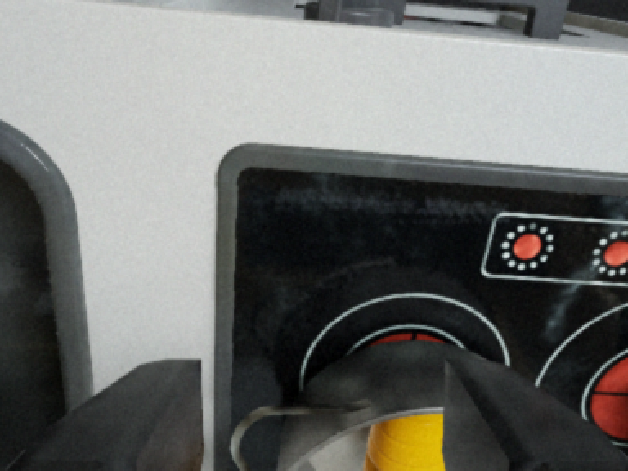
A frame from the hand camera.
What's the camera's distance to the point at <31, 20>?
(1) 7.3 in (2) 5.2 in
1
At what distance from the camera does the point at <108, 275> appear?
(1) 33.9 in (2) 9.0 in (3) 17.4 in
2
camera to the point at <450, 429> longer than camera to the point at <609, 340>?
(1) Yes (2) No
2
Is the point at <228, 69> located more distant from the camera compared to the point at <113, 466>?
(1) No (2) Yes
2
